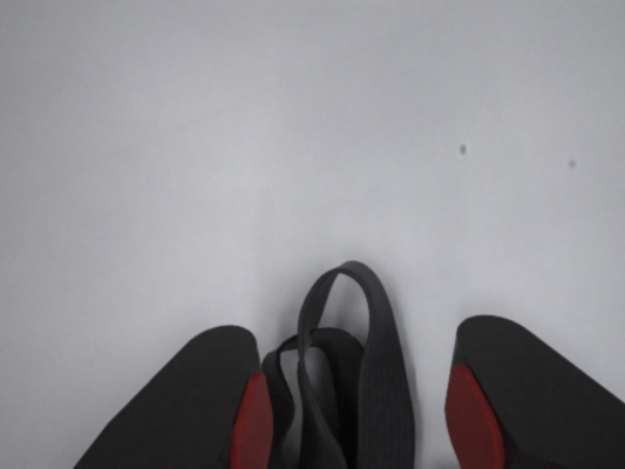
true distance the spot at pixel (x=367, y=389) to the black backpack at (x=380, y=400) = 0.008 meters.
the black backpack at (x=380, y=400) range from camera = 0.142 meters.
the spot at pixel (x=342, y=339) distance from the spot at pixel (x=391, y=344) = 0.021 meters.
estimated depth of the spot at pixel (x=391, y=344) = 0.148 meters.
depth reading for the spot at pixel (x=473, y=362) = 0.100 meters.
depth of the spot at pixel (x=342, y=339) = 0.149 meters.
sensor-to-spot at pixel (x=396, y=402) distance = 0.143 meters.
sensor-to-spot at pixel (x=367, y=389) distance = 0.140 meters.
